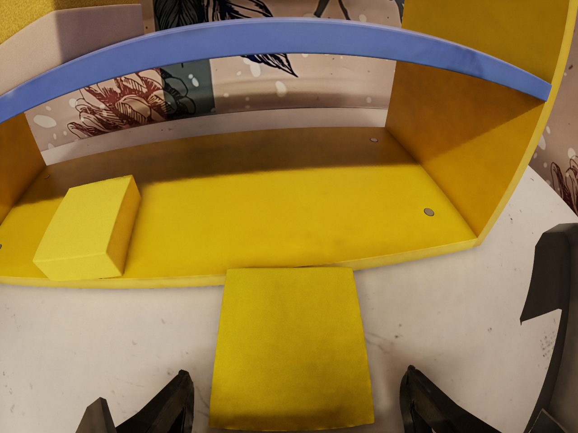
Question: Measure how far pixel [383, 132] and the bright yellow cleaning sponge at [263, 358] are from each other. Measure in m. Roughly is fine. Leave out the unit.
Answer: 0.29

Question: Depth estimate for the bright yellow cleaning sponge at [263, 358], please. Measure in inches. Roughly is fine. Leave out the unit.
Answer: 4

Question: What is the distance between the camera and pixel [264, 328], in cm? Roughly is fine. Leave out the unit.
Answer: 12

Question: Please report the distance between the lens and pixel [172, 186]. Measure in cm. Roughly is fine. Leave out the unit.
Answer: 22

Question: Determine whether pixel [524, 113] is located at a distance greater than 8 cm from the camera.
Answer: yes

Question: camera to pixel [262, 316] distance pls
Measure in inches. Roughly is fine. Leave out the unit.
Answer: 5

